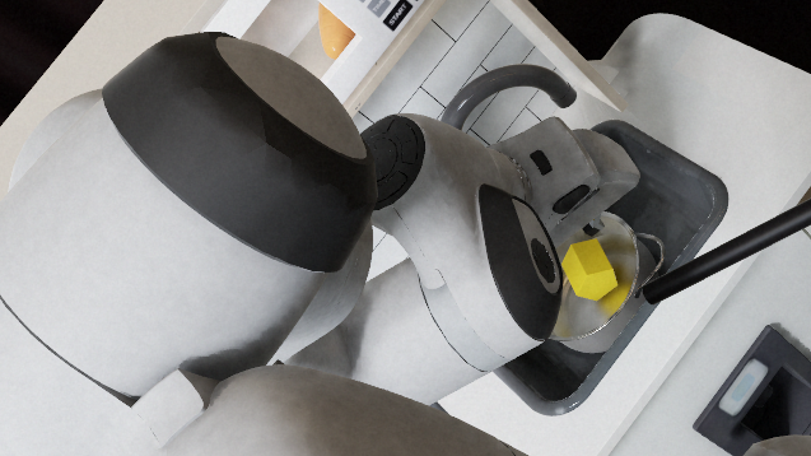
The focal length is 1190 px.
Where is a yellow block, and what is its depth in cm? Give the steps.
Pixel: (581, 274)
Endpoints: (575, 243), (602, 296)
Apparent size = sqrt((602 - 575)**2 + (296 - 243)**2) = 59 px
Physical size ~ 5.3 cm
Distance = focal length * physical size / apparent size = 1190 * 5.3 / 59 = 106.9 cm
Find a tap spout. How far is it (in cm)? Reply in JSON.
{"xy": [464, 97], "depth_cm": 98.9}
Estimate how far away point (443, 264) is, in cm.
76.2
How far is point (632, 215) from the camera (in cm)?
109.0
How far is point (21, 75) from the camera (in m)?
1.584
